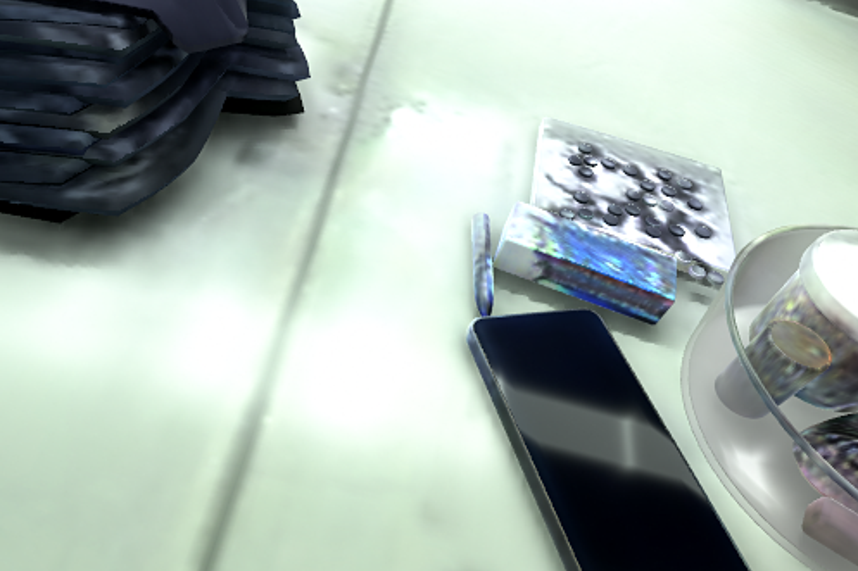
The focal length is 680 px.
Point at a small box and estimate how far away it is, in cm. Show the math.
Position in the image: (591, 264)
Opposite edges: (502, 232), (674, 295)
Apparent size = √((674 - 502)² + (295 - 232)²) = 183 px
Physical size ≈ 9.4 cm
Distance from the camera = focal length · physical size / apparent size = 680 · 9.4 / 183 = 34.9 cm
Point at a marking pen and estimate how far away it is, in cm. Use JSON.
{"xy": [484, 230], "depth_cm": 37.7}
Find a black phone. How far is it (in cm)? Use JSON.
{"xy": [675, 540], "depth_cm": 27.8}
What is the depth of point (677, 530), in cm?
28.1
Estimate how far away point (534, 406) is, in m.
0.308
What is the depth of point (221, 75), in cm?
38.1
